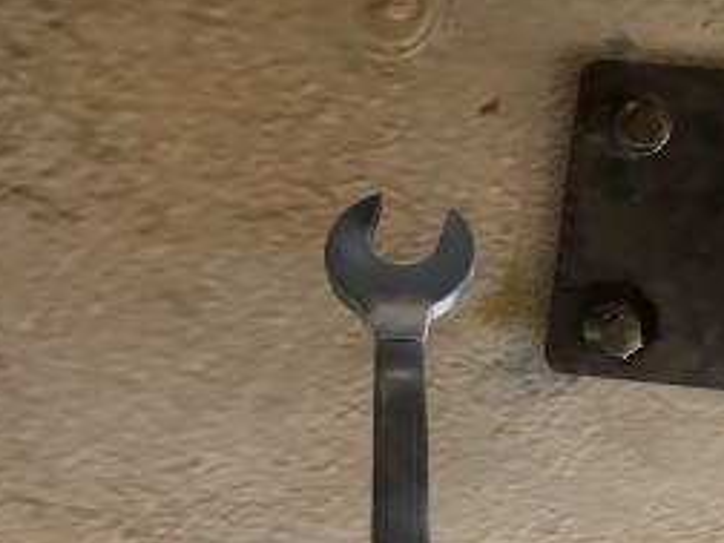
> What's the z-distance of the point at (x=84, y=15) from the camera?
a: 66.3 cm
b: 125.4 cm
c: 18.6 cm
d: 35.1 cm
d
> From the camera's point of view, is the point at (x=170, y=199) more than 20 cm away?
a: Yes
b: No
a
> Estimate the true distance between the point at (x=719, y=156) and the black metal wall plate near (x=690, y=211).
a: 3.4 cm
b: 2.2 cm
b
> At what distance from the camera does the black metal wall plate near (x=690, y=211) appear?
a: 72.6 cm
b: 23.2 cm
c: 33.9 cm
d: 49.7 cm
c
